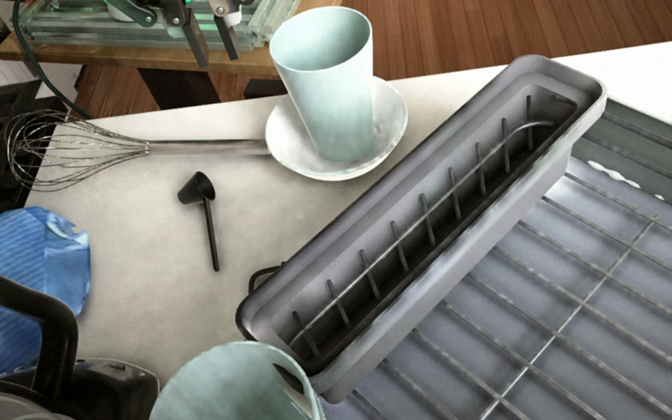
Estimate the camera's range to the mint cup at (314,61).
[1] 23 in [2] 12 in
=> [1]
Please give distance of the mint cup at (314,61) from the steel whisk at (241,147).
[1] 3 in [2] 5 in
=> [2]
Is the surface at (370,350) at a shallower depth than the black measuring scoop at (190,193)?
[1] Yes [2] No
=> [1]
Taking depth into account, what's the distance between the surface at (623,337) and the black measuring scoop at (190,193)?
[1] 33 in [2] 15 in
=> [2]
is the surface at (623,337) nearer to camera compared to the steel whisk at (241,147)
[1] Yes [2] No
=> [1]
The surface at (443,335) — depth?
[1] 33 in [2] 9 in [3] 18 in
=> [3]
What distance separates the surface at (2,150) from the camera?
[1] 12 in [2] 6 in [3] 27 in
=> [3]
